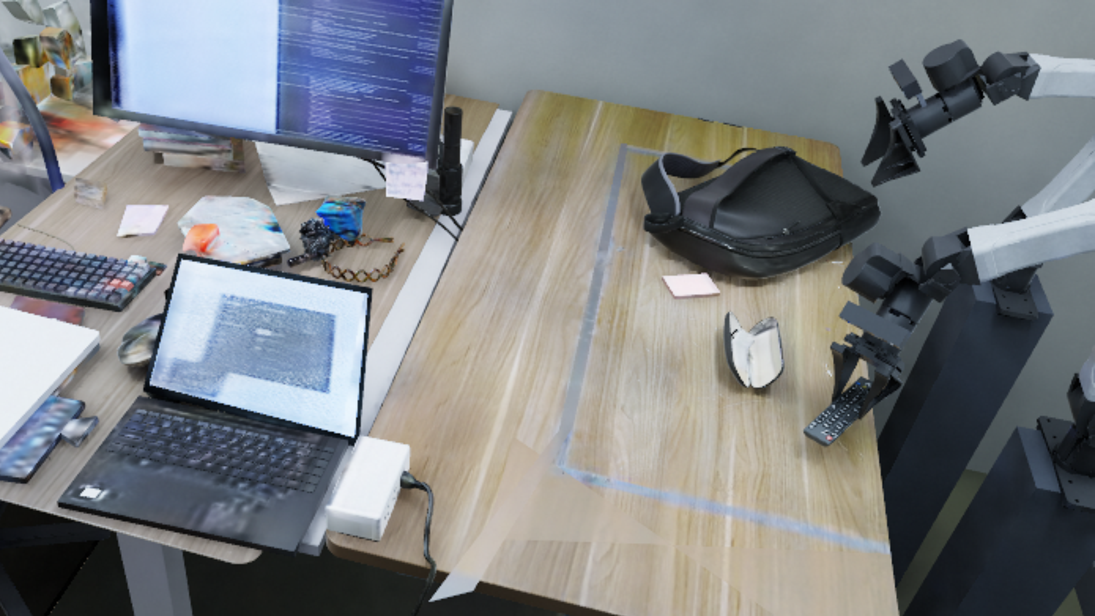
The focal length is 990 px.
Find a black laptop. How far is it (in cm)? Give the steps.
Position in the image: (268, 345)
Edge pixels: (194, 535), (251, 266)
Size in the image = √((251 − 194)² + (535 − 266)²) = 275 px
Physical size ≈ 39.4 cm
Distance = focal length × physical size / size in the image = 990 × 39.4 / 275 = 141.8 cm
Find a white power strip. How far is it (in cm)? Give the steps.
Position in the image: (378, 478)
Edge pixels: (340, 476), (396, 498)
Size in the image = √((396 − 340)² + (498 − 476)²) = 60 px
Physical size ≈ 7.8 cm
Distance = focal length × physical size / size in the image = 990 × 7.8 / 60 = 128.7 cm
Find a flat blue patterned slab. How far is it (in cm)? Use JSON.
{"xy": [11, 468], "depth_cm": 135.2}
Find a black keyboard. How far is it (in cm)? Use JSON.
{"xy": [114, 293], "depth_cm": 166.4}
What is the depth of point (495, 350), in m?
1.579
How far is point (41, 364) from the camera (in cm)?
148.7
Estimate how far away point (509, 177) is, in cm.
202.1
